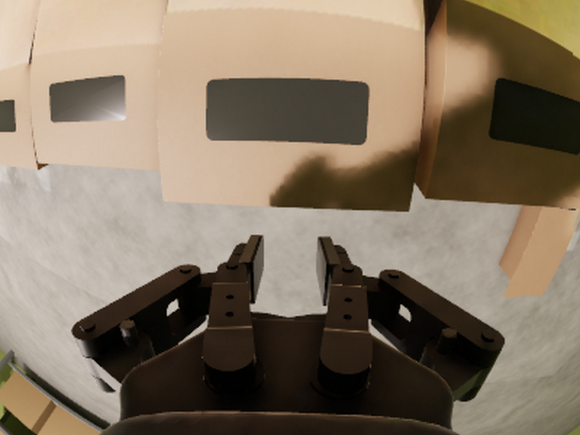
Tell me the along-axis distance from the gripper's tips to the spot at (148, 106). about 27 mm
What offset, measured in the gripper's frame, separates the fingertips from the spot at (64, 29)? left by 167 mm / up by 155 mm / forward by 19 mm
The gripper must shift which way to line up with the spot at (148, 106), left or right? left
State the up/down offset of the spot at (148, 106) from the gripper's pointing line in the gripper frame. up by 86 mm
